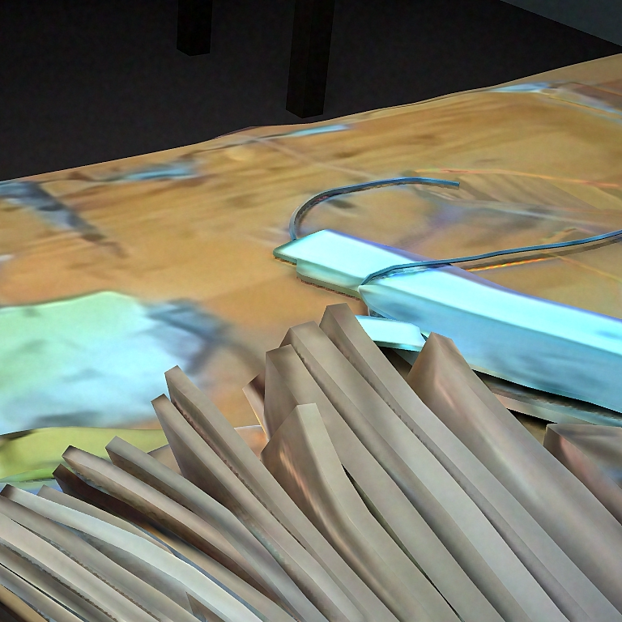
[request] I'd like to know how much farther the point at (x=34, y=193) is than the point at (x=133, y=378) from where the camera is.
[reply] 95 millimetres
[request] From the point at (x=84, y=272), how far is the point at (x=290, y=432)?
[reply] 154 millimetres
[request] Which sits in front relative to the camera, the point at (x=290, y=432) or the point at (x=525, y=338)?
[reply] the point at (x=290, y=432)
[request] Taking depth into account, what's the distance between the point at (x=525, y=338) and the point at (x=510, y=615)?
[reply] 154 millimetres
